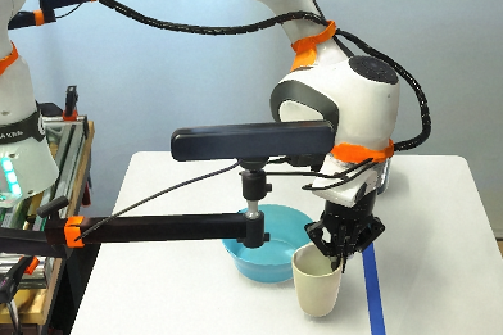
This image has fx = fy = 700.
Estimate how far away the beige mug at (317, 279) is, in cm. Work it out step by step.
True size ≈ 7.4 cm
Edge pixels: (294, 275), (339, 283)
Size in pixels = √((339 − 294)² + (283 − 275)²) = 46 px
Depth = focal length × true size ÷ size in pixels = 700 × 7.4 ÷ 46 = 112.6 cm
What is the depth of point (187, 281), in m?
1.26
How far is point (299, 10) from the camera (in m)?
1.01
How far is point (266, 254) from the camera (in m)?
1.31
